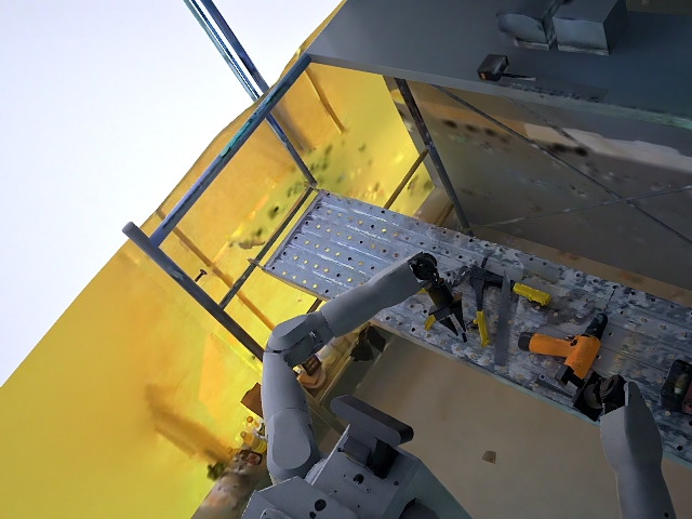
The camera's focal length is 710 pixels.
The estimated distance from the grey flat metal strip near (x=498, y=343) to the orange cordless drill near (x=583, y=349) is 0.24 m.
Checking the grey flat metal strip near (x=498, y=343) against the spot at pixel (x=382, y=431), the one with less depth is the spot at pixel (x=382, y=431).
Measured in 3D, the distance from the spot at pixel (x=644, y=444) to the spot at pixel (x=382, y=431) is 0.59 m.
Along the camera's viewing axis, the orange cordless drill near (x=583, y=349) is 1.81 m out.
